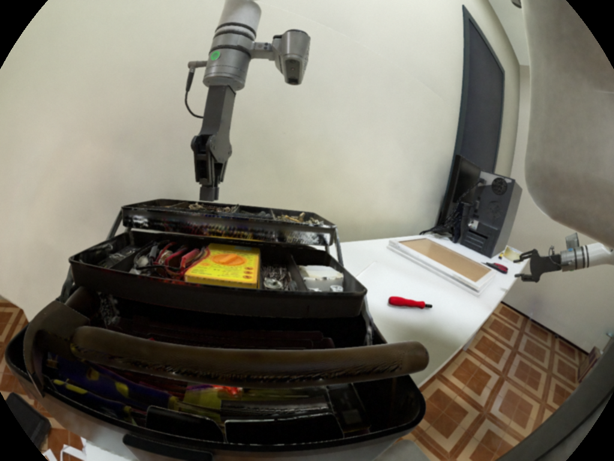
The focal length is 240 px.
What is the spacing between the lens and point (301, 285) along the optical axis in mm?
228

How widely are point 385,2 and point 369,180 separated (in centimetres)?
66.7

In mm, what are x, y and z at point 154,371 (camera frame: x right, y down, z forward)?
(-94, 87, 108)

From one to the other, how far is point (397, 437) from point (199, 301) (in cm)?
17.6

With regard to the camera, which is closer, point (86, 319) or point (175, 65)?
point (86, 319)

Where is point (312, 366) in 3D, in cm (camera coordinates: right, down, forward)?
(0.3, 8.2, 12.9)

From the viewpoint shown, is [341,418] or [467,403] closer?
[341,418]

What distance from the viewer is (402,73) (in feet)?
2.189

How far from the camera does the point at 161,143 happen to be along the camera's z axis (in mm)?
414

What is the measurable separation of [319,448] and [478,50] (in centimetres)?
178.4

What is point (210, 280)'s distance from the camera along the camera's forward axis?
0.652 feet

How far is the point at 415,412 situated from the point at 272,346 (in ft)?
0.550

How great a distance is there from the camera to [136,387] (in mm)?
123

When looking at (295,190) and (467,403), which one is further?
(467,403)

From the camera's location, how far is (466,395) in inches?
35.95

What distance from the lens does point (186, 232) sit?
26.7 centimetres

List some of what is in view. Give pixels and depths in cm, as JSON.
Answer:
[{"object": "red screwdriver", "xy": [394, 301], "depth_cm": 42.0}, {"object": "black computer case", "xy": [488, 228], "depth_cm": 82.2}]

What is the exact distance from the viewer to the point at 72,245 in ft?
1.181
